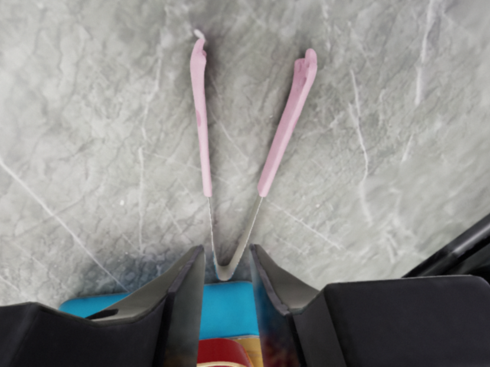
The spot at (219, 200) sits 8.9 in from the camera.
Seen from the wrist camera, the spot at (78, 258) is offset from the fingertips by 4.8 in to the left.
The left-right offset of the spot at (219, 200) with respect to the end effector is 0.2 in to the left.
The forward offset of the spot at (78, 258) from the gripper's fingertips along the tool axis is 2.1 in.
